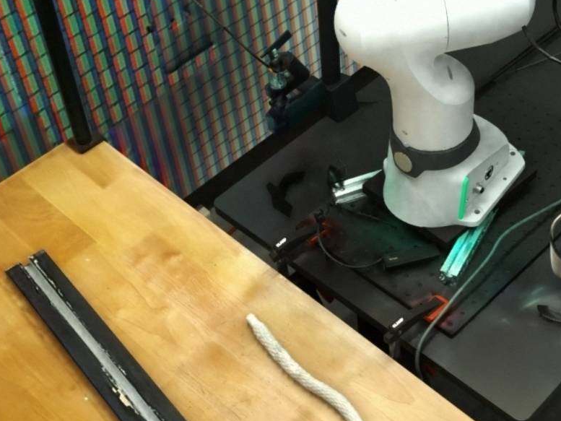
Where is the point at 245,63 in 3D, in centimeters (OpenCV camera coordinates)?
(-8.0, -33.7, 245.3)

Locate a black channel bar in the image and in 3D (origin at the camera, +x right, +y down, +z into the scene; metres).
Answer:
[65,315], at (-0.312, 0.152, 1.551)

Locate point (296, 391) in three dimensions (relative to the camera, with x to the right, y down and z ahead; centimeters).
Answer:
(2.1, 24.3, 143.8)

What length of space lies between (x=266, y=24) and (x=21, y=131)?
2.162 ft

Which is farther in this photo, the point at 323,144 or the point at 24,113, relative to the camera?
the point at 24,113

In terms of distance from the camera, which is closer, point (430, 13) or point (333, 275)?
point (430, 13)

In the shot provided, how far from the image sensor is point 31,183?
5.736ft

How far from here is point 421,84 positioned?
1.36m

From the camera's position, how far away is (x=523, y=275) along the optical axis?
1526 mm

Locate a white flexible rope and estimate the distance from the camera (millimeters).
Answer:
(334, 397), 1405 millimeters

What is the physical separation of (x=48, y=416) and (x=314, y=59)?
1.41 metres

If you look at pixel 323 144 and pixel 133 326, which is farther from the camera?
pixel 323 144

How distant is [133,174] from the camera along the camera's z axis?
5.725ft

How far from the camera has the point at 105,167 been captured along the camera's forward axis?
1.76 meters

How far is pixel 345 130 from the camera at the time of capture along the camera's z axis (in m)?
1.77

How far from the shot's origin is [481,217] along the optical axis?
1.54 m

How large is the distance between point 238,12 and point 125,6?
1.065 feet

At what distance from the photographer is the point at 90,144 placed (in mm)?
1801

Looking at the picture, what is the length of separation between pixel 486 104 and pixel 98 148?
65.1 centimetres
